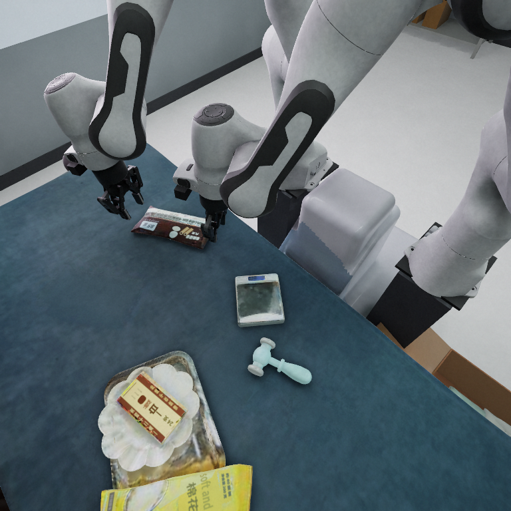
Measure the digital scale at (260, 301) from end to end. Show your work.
Actual size ≈ 10.4 cm
Opposite edges: (236, 302), (281, 298)
Apparent size = √((281 − 236)² + (302 − 298)²) = 45 px
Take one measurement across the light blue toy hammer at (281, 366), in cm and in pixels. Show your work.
Actual size ≈ 12.4 cm
Opposite edges: (253, 352), (310, 381)
Apparent size = √((310 − 253)² + (381 − 352)²) = 64 px
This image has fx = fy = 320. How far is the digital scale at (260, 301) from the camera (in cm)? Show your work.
Distance from the camera = focal length × actual size ÷ apparent size = 320 × 10.4 ÷ 45 = 74.0 cm
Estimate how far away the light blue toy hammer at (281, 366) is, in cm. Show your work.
Distance from the camera = focal length × actual size ÷ apparent size = 320 × 12.4 ÷ 64 = 62.0 cm
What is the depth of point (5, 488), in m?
0.546
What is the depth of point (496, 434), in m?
0.589
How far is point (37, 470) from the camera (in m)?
0.560
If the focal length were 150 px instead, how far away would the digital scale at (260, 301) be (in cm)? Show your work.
Distance from the camera = focal length × actual size ÷ apparent size = 150 × 10.4 ÷ 45 = 34.7 cm
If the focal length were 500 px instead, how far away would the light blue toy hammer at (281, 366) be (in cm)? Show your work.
Distance from the camera = focal length × actual size ÷ apparent size = 500 × 12.4 ÷ 64 = 96.9 cm
